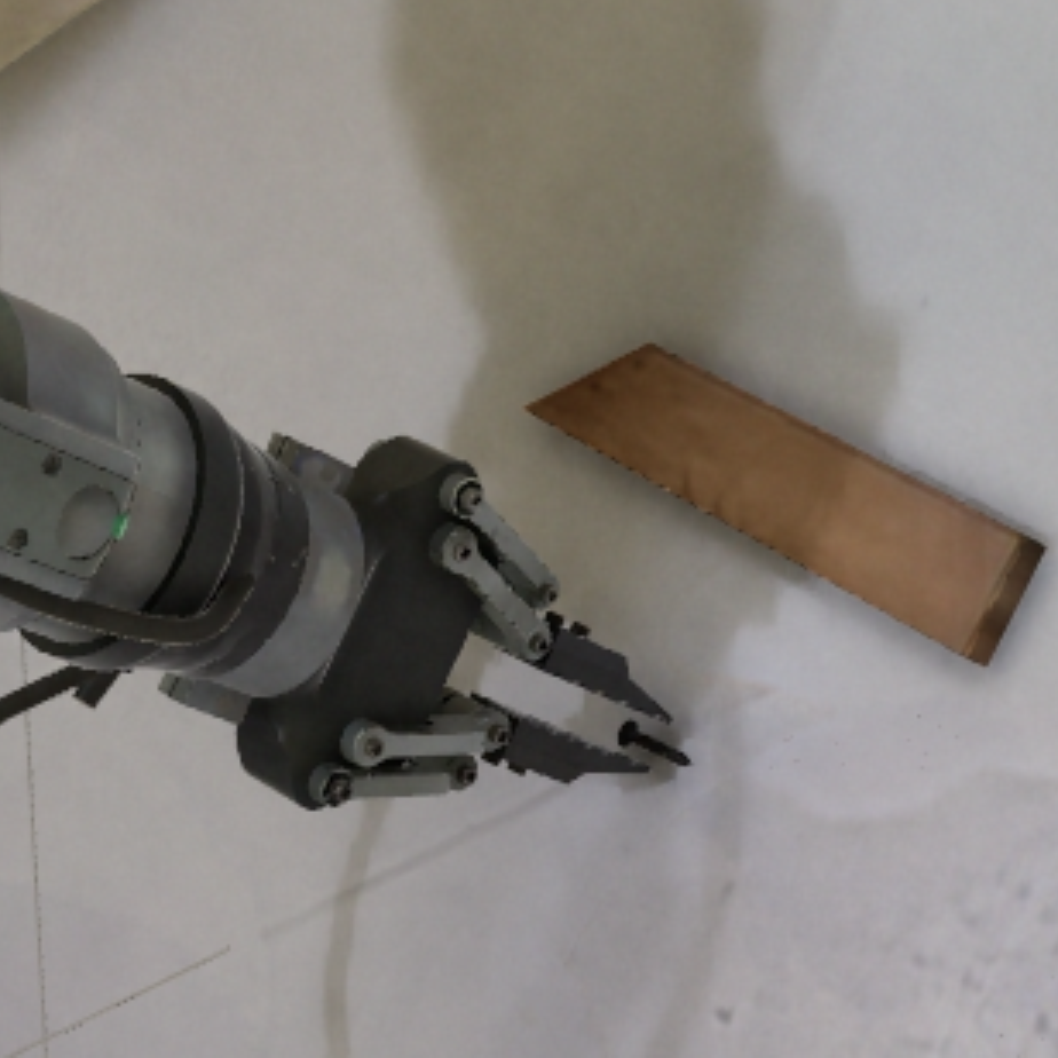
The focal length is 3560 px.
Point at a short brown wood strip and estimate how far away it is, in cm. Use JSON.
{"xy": [750, 441], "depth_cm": 95.2}
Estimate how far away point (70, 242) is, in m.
1.210
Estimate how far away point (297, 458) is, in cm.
84.2
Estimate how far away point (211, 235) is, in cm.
115.8
